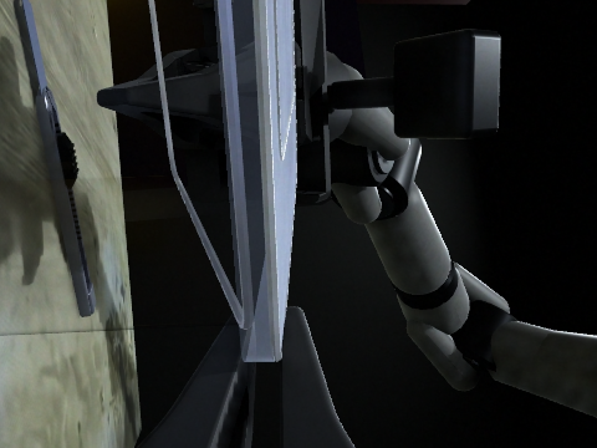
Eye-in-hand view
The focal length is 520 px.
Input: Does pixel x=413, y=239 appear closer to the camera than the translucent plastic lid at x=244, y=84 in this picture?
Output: No.
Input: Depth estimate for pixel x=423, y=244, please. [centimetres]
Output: 43.6 cm.
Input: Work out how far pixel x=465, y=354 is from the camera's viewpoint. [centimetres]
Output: 53.6 cm.
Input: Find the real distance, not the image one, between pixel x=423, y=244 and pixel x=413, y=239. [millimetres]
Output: 14 mm.
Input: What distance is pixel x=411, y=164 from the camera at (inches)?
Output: 15.0 in.
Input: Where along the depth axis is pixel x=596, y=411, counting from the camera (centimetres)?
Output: 45.0 cm.
